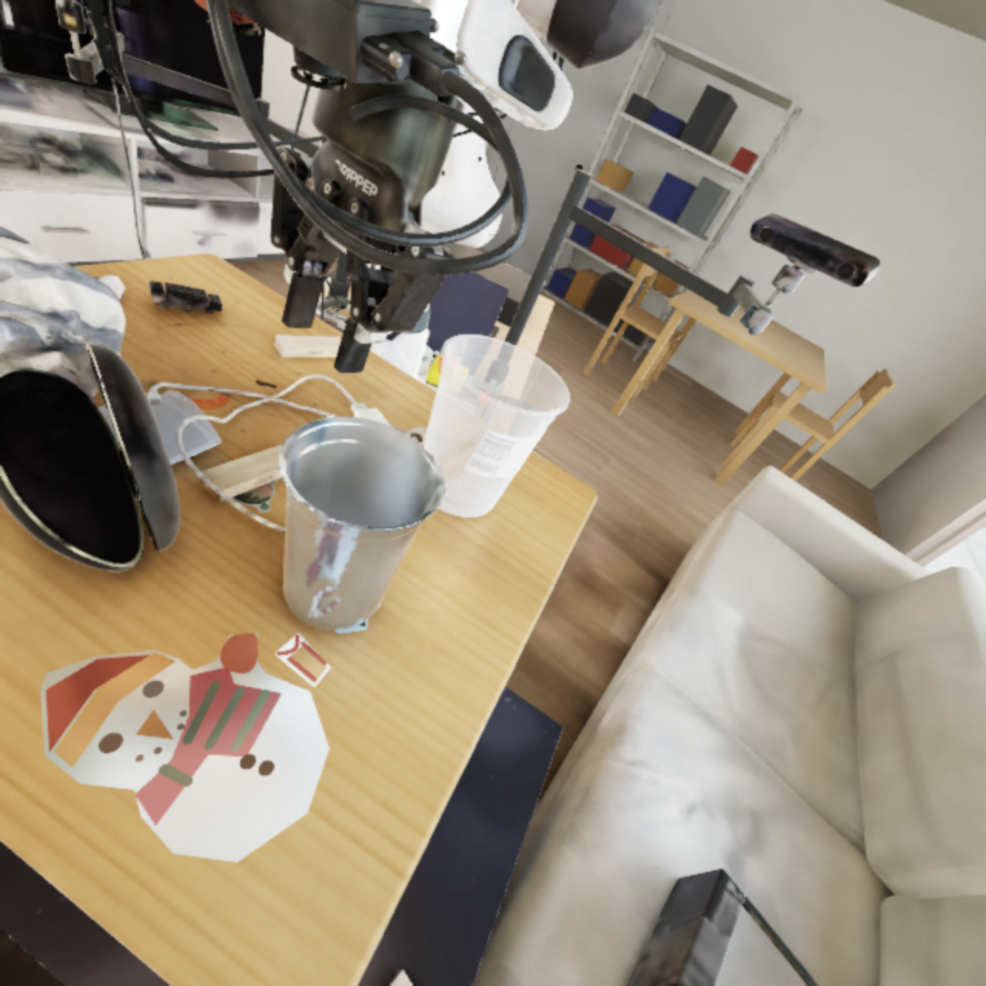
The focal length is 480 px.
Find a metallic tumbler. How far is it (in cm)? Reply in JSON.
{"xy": [347, 546], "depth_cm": 26.4}
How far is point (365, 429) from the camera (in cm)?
31.2
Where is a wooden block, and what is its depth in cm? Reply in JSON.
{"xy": [284, 344], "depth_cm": 53.2}
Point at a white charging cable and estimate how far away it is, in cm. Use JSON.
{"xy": [355, 405], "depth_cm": 49.2}
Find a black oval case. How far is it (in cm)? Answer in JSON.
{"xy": [54, 441], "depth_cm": 33.3}
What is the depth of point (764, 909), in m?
0.878
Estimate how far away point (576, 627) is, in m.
1.674
